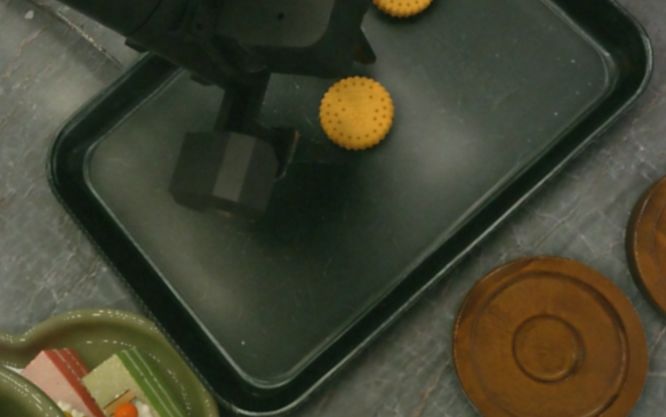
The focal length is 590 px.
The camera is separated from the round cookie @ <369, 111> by 38 centimetres.
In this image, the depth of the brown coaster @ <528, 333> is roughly 36 centimetres.
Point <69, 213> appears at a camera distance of 37 centimetres.
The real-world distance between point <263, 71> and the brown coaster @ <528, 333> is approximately 22 centimetres.
